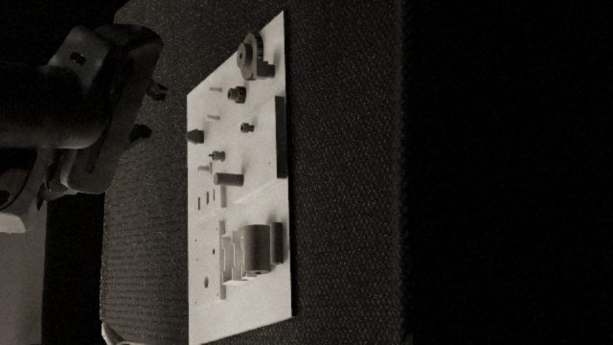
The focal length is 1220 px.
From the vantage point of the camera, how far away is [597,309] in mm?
1280

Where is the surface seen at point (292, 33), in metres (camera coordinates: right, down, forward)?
(-0.017, -0.173, 1.509)

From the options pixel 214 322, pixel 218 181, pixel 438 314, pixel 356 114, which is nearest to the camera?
pixel 438 314

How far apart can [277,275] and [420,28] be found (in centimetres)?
40.2

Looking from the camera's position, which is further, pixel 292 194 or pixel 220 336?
pixel 220 336

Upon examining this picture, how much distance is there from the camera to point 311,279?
1.407 metres

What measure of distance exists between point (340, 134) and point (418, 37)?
0.590 feet

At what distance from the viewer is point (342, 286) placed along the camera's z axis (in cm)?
133.1

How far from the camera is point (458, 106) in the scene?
1235 mm

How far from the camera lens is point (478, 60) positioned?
1.250 m

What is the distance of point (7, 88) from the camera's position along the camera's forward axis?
120.9 cm

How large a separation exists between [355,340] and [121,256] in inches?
38.16

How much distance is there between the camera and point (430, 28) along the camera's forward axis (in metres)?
1.232

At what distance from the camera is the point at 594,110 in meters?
1.290

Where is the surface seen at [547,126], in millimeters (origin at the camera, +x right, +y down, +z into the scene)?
(251, -48, 1268)

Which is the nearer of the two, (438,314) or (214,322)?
(438,314)

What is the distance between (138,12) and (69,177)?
0.868 metres
